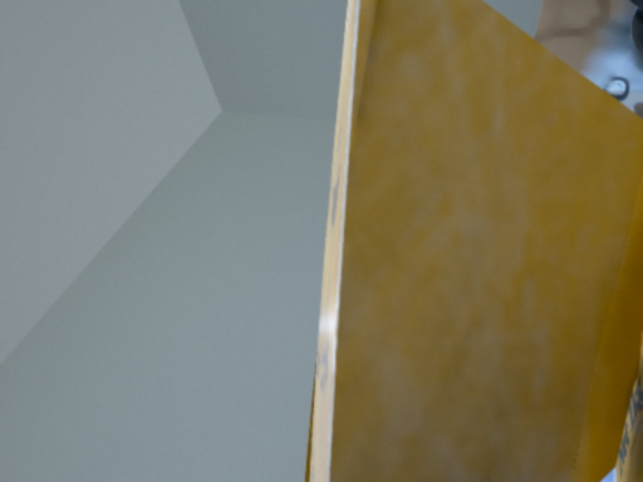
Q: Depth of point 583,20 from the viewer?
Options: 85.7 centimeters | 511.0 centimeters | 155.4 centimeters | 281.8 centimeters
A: 155.4 centimeters
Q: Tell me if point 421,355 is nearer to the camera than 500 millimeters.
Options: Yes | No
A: Yes
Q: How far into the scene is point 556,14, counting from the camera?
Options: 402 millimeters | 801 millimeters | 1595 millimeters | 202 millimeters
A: 1595 millimeters
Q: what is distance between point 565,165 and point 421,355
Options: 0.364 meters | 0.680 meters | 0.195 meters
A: 0.195 meters
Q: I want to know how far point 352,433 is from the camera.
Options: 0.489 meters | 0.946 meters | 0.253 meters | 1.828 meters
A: 0.253 meters
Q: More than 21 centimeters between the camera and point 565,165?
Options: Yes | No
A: Yes
